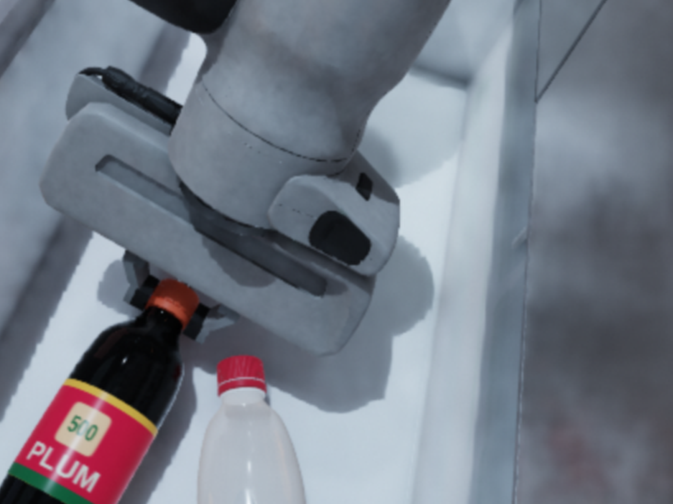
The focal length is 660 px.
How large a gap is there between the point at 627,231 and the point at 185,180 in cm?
20.3

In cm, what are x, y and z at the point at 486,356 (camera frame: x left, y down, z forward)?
(-9.0, 6.4, 41.6)

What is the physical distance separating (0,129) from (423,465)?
1.118 feet

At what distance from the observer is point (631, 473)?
6.06 inches

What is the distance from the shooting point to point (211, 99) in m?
0.30

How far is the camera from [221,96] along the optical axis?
11.66 inches

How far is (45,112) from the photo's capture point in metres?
0.42

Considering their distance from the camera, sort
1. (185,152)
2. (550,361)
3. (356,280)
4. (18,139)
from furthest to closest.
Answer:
1. (18,139)
2. (356,280)
3. (185,152)
4. (550,361)

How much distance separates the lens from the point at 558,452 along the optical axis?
0.617 feet

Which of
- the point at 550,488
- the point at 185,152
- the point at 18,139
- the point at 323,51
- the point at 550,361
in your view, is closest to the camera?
the point at 550,488

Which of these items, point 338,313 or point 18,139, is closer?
point 338,313

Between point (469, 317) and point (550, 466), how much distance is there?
0.28 metres

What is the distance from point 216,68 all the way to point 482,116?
34.9 cm

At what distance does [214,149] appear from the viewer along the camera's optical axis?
305mm

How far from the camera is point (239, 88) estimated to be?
0.957 ft

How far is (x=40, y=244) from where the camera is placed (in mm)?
461

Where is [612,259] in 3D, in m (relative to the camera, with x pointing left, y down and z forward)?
(-0.076, 0.002, 0.193)

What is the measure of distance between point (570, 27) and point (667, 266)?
0.520 feet

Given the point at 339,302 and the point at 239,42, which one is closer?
the point at 239,42

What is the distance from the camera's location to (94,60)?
0.48 meters

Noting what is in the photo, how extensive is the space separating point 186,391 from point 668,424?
34.8cm

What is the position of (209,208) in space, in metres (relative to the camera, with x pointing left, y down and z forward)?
(0.065, -0.022, 0.335)
